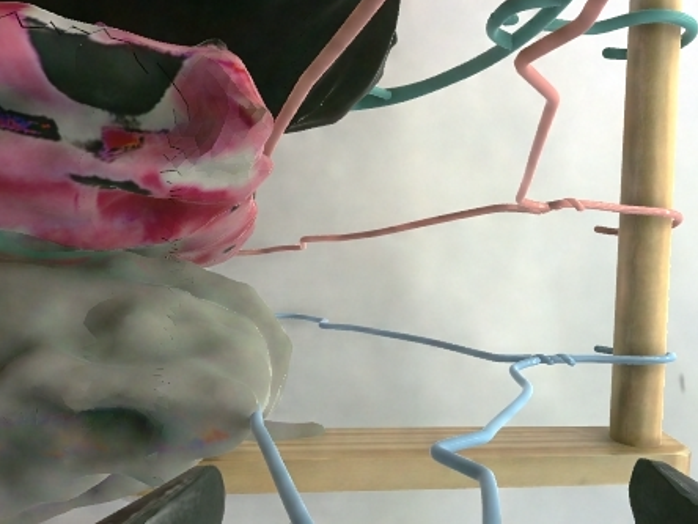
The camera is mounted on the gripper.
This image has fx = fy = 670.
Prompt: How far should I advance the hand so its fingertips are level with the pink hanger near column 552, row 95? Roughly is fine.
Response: Close to 0.10 metres.

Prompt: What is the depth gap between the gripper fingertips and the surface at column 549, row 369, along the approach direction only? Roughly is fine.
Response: It's 0.29 metres.

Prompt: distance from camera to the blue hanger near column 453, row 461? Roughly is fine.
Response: Around 0.18 metres.

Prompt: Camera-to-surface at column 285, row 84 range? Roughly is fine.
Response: Approximately 0.31 metres.

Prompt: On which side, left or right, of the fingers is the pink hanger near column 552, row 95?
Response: Right, that's it.

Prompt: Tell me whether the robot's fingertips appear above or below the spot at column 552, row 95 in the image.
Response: The robot's fingertips appear below the spot at column 552, row 95 in the image.

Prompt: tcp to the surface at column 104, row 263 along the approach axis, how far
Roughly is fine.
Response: 0.13 metres or so.

